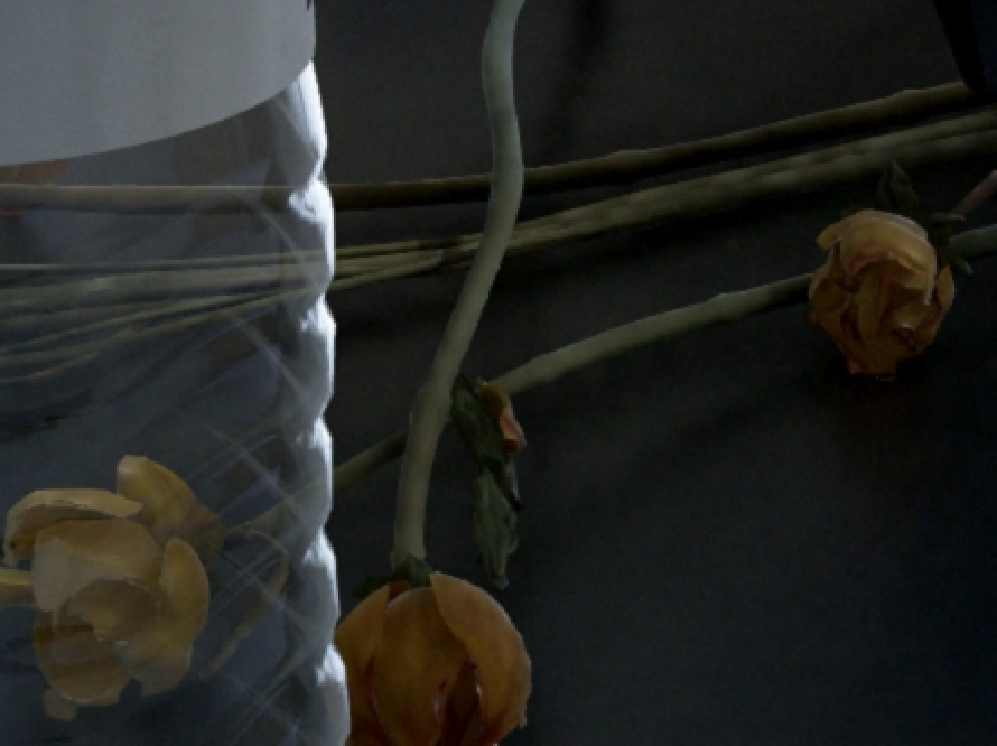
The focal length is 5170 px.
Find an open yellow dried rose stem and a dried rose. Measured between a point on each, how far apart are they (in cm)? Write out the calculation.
Open yellow dried rose stem: at (583, 357), depth ≈ 62.5 cm
Dried rose: at (883, 247), depth ≈ 63.9 cm
Gap in the image plane ≈ 4.0 cm
Depth gap = 63.9 - 62.5 = 1.4 cm
Total distance = √(gap in the image plane² + depth gap²) = √(4.0² + 1.4²) = 4.2 cm
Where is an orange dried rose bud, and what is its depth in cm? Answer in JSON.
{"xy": [433, 684], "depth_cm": 52.7}
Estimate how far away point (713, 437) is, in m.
0.630
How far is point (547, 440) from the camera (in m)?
0.632
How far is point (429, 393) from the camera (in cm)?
59.1
